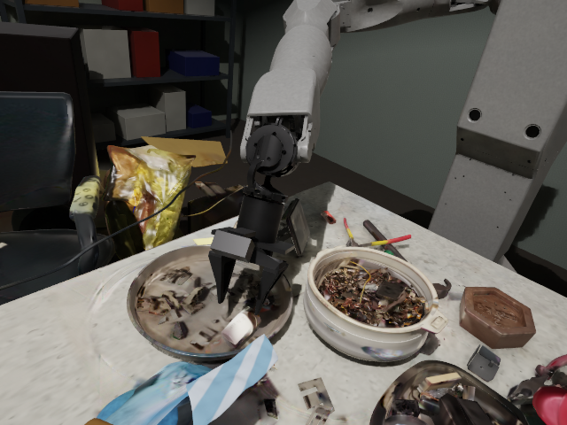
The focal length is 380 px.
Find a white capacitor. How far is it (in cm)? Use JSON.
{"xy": [236, 328], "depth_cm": 51.8}
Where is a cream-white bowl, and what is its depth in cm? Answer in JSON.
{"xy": [369, 336], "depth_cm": 48.6}
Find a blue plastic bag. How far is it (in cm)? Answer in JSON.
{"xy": [171, 379], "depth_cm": 42.7}
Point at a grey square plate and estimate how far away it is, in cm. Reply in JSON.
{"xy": [297, 218], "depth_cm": 71.5}
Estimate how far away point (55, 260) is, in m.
1.044
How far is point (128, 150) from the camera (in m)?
1.386
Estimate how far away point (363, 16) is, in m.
0.833
